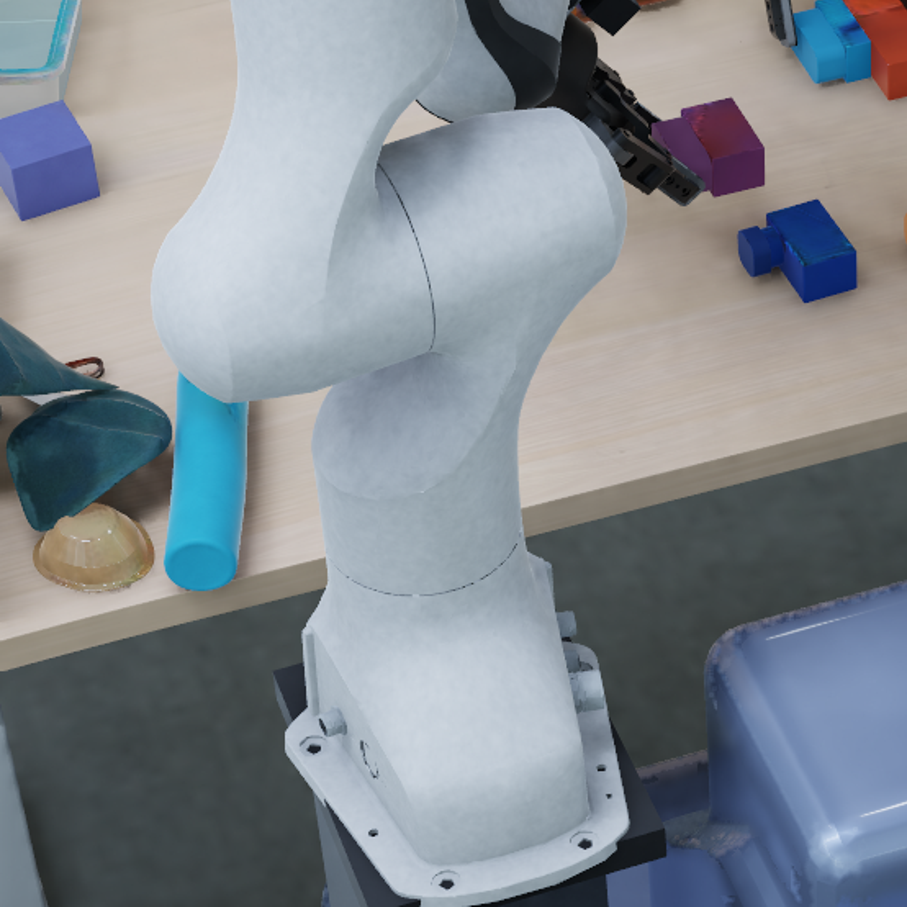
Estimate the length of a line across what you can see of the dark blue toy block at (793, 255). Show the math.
Actual size ≈ 7.2 cm
Opposite edges: (745, 270), (847, 240)
Apparent size = √((847 - 745)² + (270 - 240)²) = 106 px
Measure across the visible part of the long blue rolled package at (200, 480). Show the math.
Actual size ≈ 4.5 cm
Opposite edges: (172, 479), (245, 484)
Apparent size = √((245 - 172)² + (484 - 479)²) = 73 px
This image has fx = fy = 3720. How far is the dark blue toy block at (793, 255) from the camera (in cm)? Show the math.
Distance from the camera = focal length × actual size / apparent size = 3720 × 7.2 / 106 = 252.7 cm
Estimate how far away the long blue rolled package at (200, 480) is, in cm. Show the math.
Distance from the camera = focal length × actual size / apparent size = 3720 × 4.5 / 73 = 229.3 cm
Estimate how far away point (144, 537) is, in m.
2.299
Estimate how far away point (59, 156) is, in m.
2.538
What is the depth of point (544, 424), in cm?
235.8
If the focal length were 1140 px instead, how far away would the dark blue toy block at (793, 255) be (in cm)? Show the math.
Distance from the camera = focal length × actual size / apparent size = 1140 × 7.2 / 106 = 77.4 cm
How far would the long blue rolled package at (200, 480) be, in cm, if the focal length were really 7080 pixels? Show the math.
Distance from the camera = focal length × actual size / apparent size = 7080 × 4.5 / 73 = 436.4 cm
